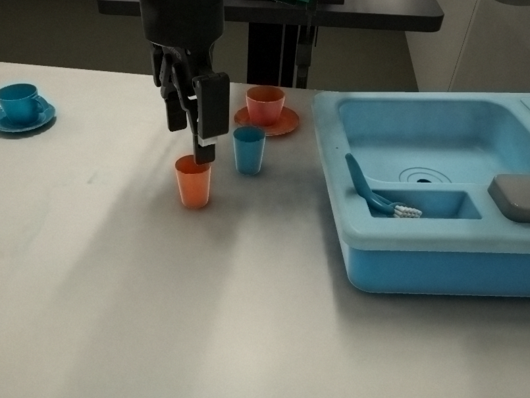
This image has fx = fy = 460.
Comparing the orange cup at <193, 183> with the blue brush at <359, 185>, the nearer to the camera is the blue brush.
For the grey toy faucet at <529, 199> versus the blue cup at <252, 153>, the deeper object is the blue cup.
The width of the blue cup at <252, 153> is 3.6 cm.
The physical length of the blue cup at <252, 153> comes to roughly 6.3 cm.
